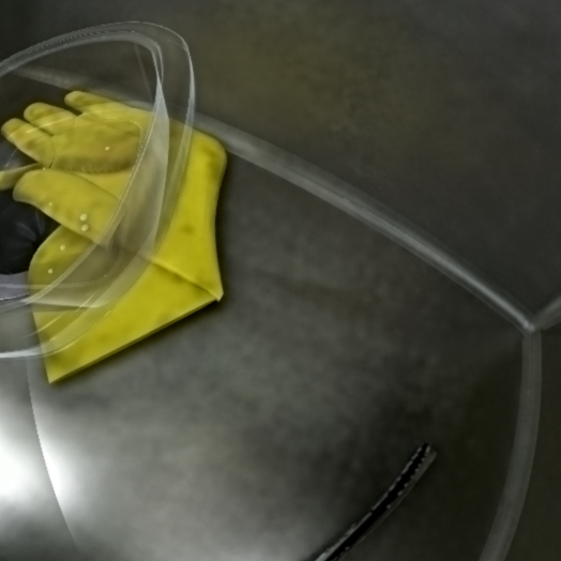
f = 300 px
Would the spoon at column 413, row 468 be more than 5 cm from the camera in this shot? yes
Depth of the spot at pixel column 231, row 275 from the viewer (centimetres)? ~14.7 cm
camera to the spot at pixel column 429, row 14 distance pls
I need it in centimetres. ~8.3 cm
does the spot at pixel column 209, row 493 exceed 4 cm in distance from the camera yes
